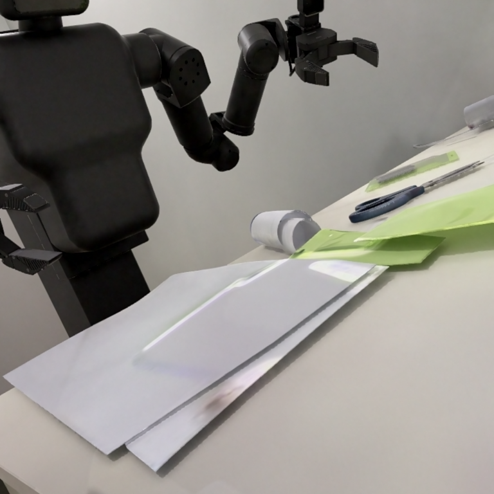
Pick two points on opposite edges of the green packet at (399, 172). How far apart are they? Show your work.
Actual span ≈ 15.4 cm
Edge pixels: (368, 184), (456, 153)
Span in the image = √((456 − 368)² + (184 − 153)²) = 93 px
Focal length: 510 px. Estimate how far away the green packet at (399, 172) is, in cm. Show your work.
Depth = focal length × actual span / span in the image = 510 × 15.4 / 93 = 84.5 cm
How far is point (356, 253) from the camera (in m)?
0.460
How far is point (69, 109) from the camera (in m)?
0.816
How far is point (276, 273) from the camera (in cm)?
49.0
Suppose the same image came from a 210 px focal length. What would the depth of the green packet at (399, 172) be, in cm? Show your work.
Depth = focal length × actual span / span in the image = 210 × 15.4 / 93 = 34.8 cm
